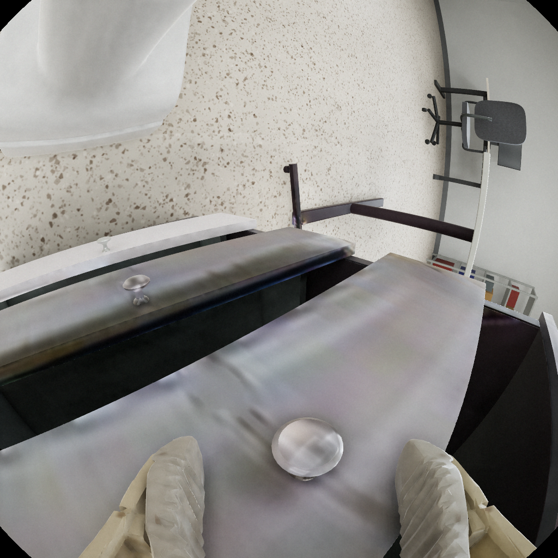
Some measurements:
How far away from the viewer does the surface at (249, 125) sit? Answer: 78.2 cm
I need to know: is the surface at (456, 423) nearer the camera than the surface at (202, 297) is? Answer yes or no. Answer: No
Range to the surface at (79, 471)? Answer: 7.0 cm
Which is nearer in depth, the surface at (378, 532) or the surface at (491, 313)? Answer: The surface at (378, 532)
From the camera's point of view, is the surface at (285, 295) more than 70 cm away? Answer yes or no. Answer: No
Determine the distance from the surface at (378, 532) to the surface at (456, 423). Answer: 36.2 cm
